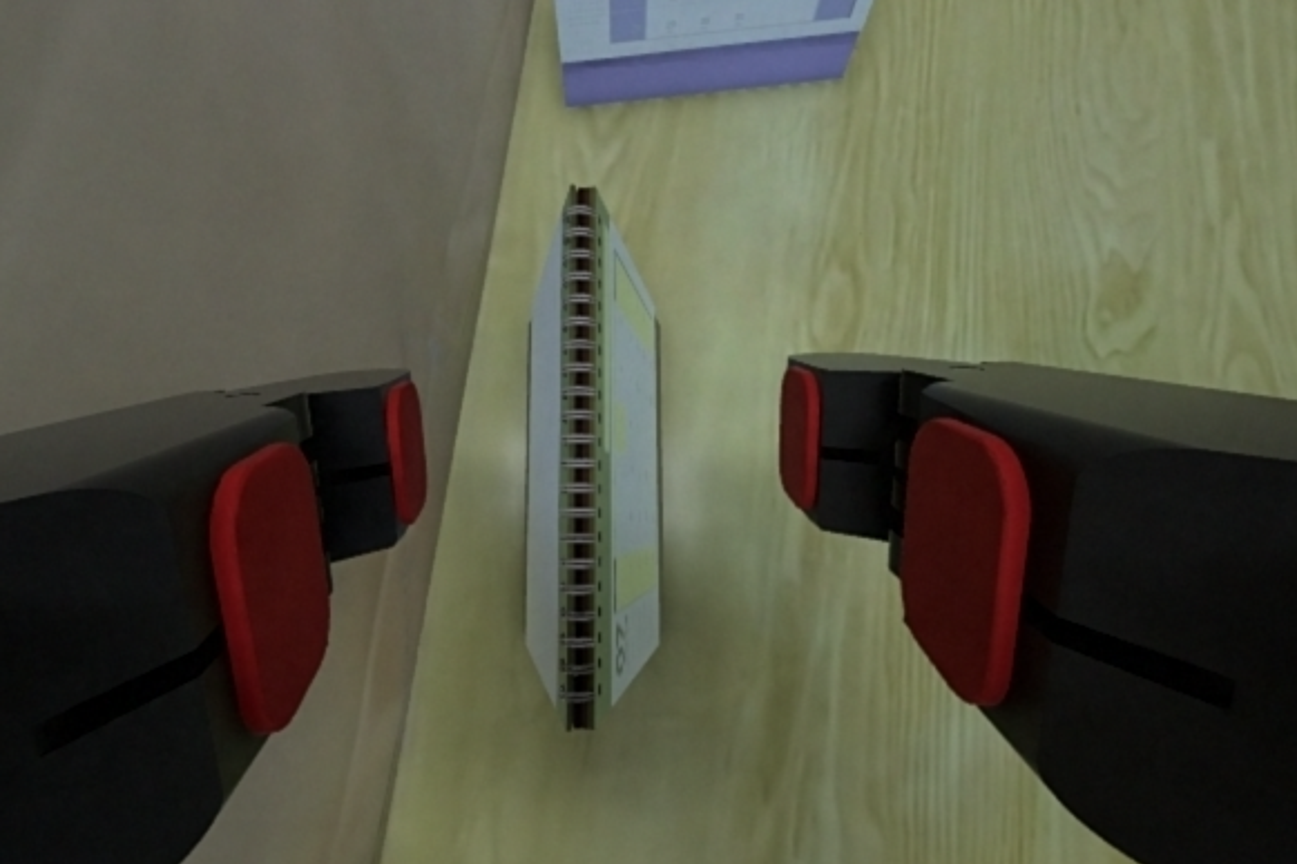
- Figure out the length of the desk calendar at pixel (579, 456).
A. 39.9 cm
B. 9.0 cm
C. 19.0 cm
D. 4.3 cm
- C
